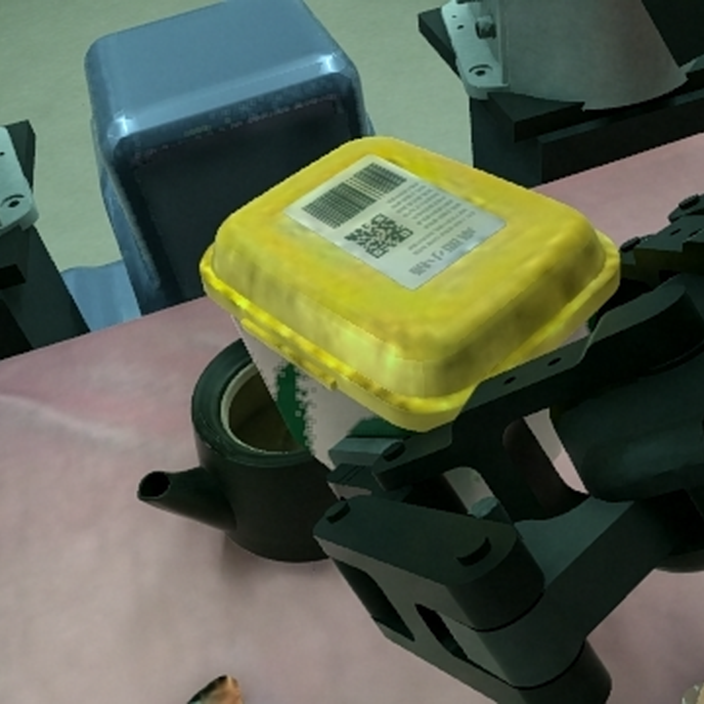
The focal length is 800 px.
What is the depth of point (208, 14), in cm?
69.8
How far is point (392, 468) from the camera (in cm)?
15.4
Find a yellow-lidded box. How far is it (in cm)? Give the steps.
Pixel: (349, 241)
Edges: (257, 367), (541, 194)
Span in the image = √((541 − 257)² + (367 − 194)²) = 333 px
Real span ≈ 8.4 cm
Depth = focal length × real span / span in the image = 800 × 8.4 / 333 = 20.2 cm
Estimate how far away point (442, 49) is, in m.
0.629
